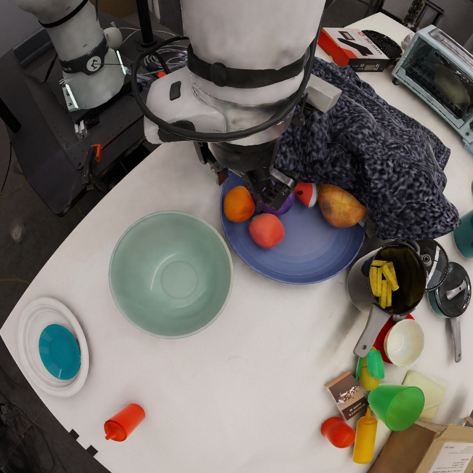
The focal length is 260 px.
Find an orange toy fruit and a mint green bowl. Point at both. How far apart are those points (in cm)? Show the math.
Orange toy fruit: at (243, 210), depth ≈ 38.4 cm
Mint green bowl: at (187, 254), depth ≈ 38.0 cm
Difference in the image plane ≈ 11.1 cm
Depth difference = 38.4 − 38.0 = 0.4 cm
Distance = √(difference in the image plane² + depth difference²) = √(11.1² + 0.4²) = 11.1 cm
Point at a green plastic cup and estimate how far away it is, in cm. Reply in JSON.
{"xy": [405, 405], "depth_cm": 29.9}
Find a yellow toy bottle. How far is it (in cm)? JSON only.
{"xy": [365, 441], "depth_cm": 27.7}
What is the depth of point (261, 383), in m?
0.33
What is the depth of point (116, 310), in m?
0.34
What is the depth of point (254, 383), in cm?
33.2
